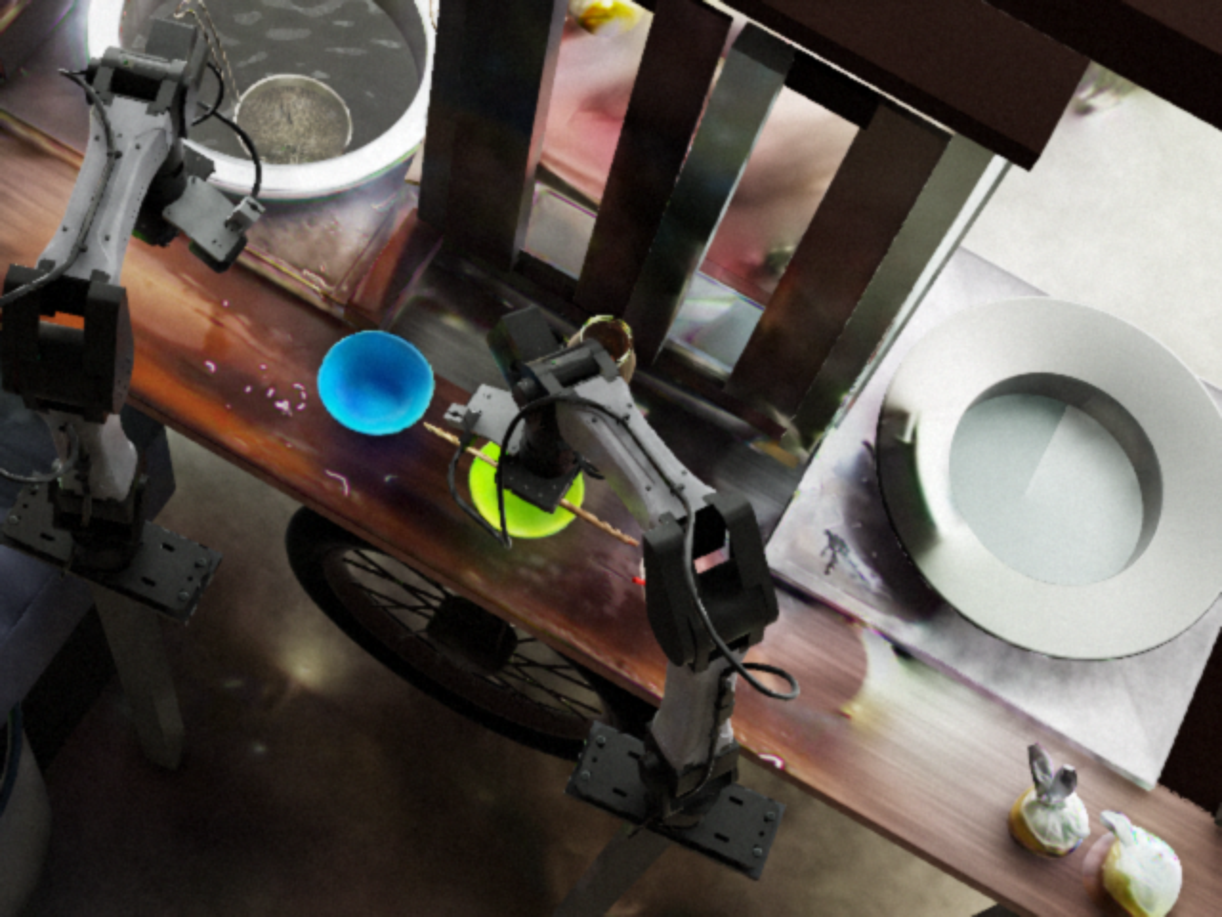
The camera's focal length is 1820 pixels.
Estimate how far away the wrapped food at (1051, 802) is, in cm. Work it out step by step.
Actual span ≈ 6.5 cm
Edge pixels: (1021, 794), (1086, 812)
Span in pixels = sqrt((1086 - 1021)^2 + (812 - 794)^2) = 67 px
Distance from the camera = focal length * actual span / span in pixels = 1820 * 6.5 / 67 = 176.6 cm
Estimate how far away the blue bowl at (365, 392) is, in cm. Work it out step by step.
Actual span ≈ 12.1 cm
Edge pixels: (316, 383), (433, 383)
Span in pixels = 433 - 316 = 117 px
Distance from the camera = focal length * actual span / span in pixels = 1820 * 12.1 / 117 = 188.2 cm
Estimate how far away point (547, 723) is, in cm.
258.0
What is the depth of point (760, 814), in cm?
180.8
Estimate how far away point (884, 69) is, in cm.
142.0
